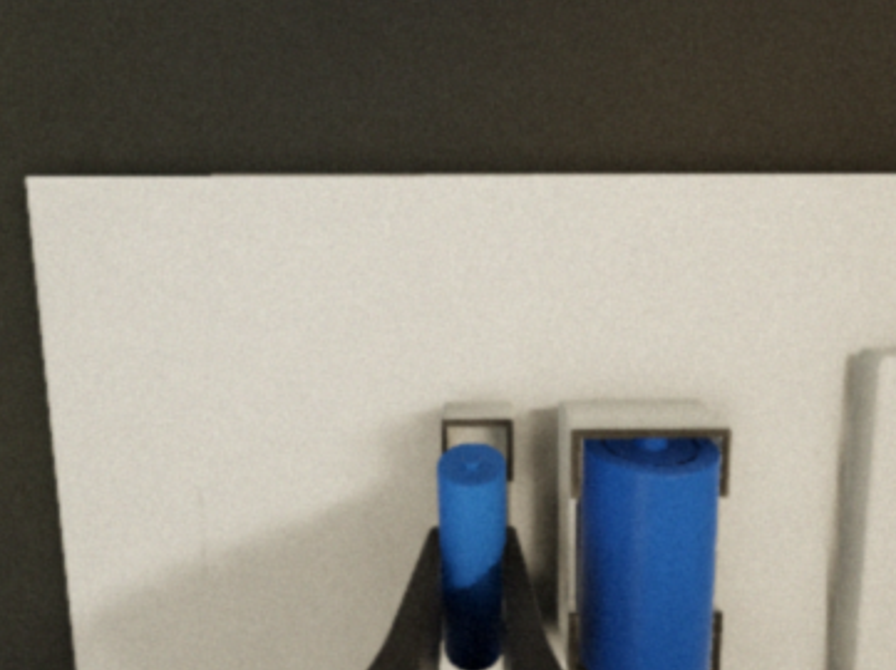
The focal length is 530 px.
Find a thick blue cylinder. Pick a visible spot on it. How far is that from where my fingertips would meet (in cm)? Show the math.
Where the fingertips would meet: pixel (476, 547), depth ≈ 12.1 cm
Thick blue cylinder: pixel (639, 643), depth ≈ 12.1 cm
Ahead = object depth - fingertip depth = 12.1 - 12.1 = 0.0 cm
Right of the fingertips ≈ 3.7 cm
Down from the fingertips ≈ 2.2 cm
Distance = √(ahead² + right² + down²) = √(0.0² + 3.7² + 2.2²) = 4.3 cm
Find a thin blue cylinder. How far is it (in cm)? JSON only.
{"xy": [480, 487], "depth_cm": 10.4}
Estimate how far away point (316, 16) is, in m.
0.142
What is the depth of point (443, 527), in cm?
11.0
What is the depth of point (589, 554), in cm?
12.9
